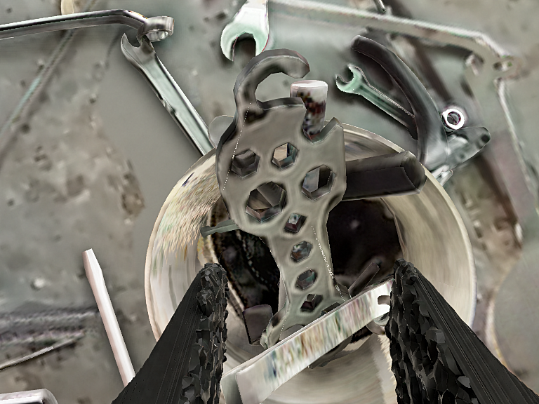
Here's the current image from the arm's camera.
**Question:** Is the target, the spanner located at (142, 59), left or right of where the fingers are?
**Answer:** left

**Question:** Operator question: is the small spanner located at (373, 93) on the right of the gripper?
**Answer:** Yes

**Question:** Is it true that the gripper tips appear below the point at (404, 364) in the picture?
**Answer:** No

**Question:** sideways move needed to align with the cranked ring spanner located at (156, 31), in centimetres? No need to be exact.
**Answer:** 8 left

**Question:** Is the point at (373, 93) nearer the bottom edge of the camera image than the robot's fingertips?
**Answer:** No

